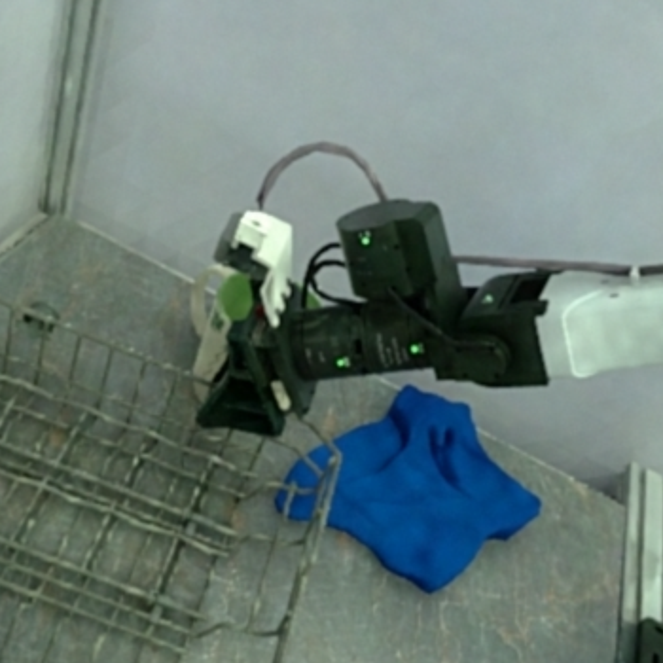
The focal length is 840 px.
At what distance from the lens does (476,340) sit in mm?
560

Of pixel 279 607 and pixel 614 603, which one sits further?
pixel 614 603

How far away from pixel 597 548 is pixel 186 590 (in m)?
0.439

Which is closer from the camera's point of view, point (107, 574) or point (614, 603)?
point (107, 574)

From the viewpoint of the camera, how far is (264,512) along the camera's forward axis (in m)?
0.741

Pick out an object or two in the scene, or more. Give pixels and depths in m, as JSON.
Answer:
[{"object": "blue cloth", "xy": [427, 504], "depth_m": 0.797}]

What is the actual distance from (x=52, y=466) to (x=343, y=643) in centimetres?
28.6

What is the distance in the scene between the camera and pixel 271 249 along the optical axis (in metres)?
0.603

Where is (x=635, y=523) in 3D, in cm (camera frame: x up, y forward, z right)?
(-20.8, 90.1, 32.4)

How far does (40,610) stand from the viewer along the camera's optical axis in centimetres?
60.1

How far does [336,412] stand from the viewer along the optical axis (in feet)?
2.851

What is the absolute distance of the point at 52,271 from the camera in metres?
0.871

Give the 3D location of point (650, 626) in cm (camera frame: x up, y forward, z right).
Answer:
(-27.8, 78.3, 29.8)

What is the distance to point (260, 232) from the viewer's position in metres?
0.570

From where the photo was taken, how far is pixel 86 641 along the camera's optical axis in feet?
1.958

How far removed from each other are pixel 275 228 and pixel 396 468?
29.8 centimetres

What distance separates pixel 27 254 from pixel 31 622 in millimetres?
421
